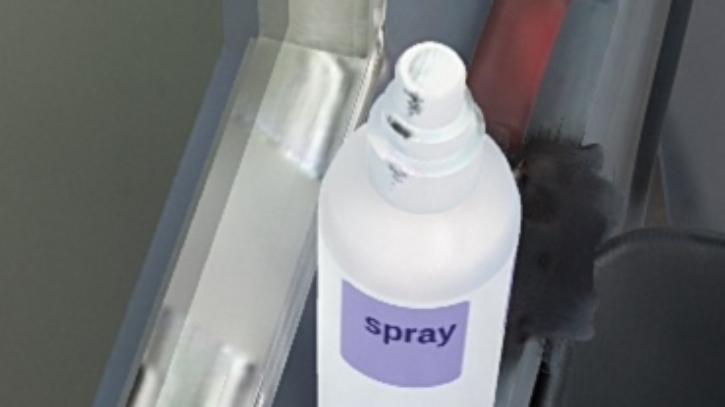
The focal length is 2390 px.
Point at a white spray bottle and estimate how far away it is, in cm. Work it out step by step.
Location: (446, 278)
Endpoints: (318, 305), (504, 323)
Apparent size = √((504 − 318)² + (323 − 305)²) = 187 px
Real size ≈ 4.7 cm
Depth = focal length × real size / apparent size = 2390 × 4.7 / 187 = 60.1 cm
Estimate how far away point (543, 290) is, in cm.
69.1
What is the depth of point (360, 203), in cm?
55.8
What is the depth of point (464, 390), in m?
0.618
